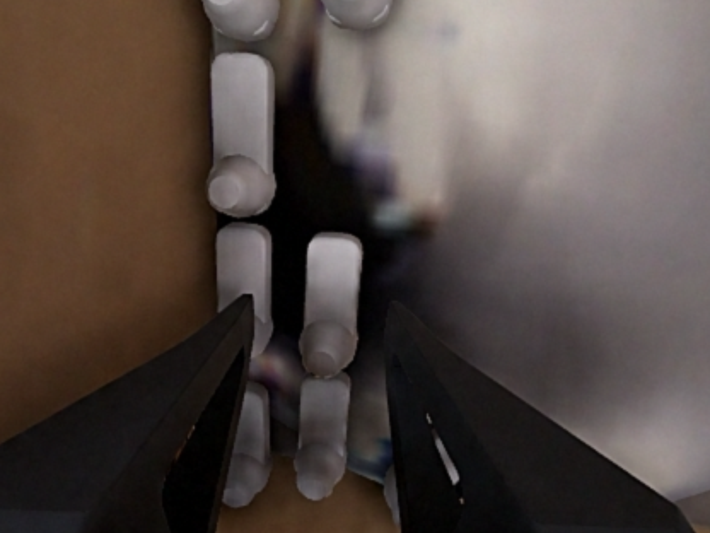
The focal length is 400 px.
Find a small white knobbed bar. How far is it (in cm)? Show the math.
Location: (331, 340)
Opposite edges: (325, 377), (338, 232)
Apparent size = √((338 - 325)² + (377 - 232)²) = 146 px
Real size ≈ 4.5 cm
Depth = focal length × real size / apparent size = 400 × 4.5 / 146 = 12.3 cm
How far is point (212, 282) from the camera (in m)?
0.148
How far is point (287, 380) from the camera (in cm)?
15.1
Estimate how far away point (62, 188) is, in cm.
7.6
